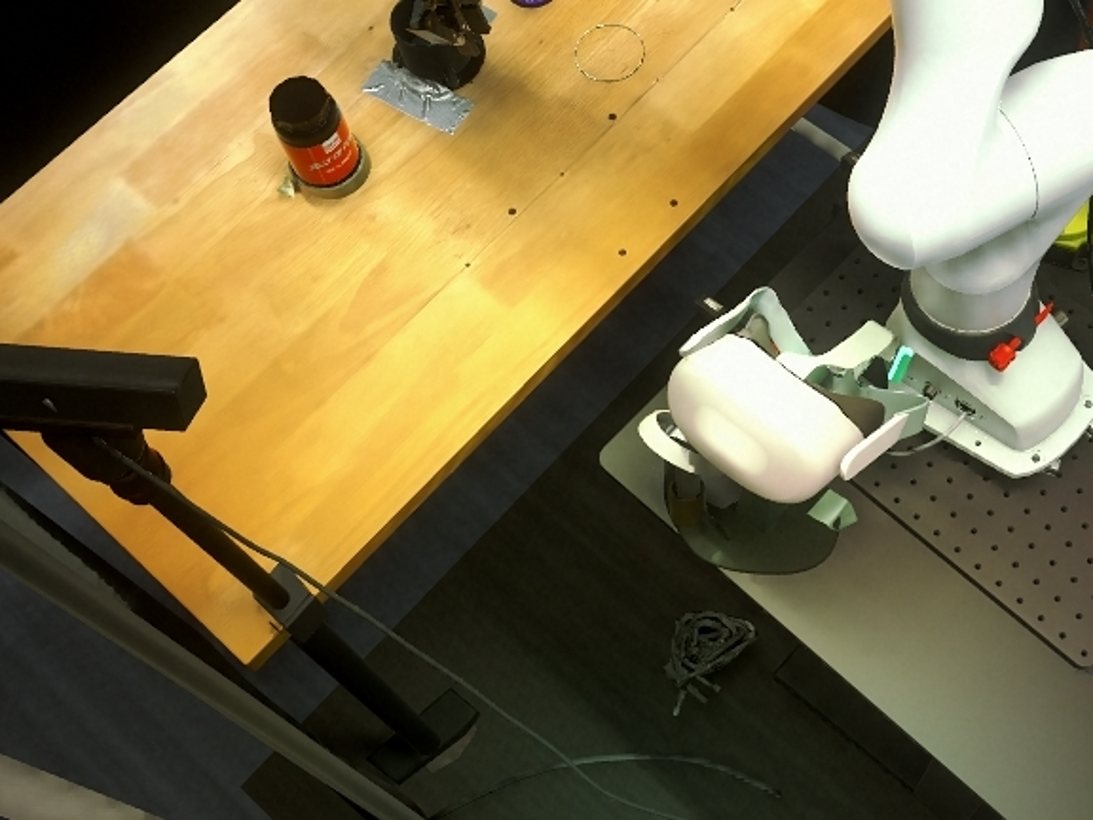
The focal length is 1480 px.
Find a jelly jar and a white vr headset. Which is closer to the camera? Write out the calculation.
Jelly jar: at (295, 99), depth ≈ 151.4 cm
White vr headset: at (799, 437), depth ≈ 125.3 cm
Depths: 125.3 < 151.4
Closer to the camera: white vr headset
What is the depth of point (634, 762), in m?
2.210
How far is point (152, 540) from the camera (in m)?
1.457
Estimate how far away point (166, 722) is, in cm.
225.3
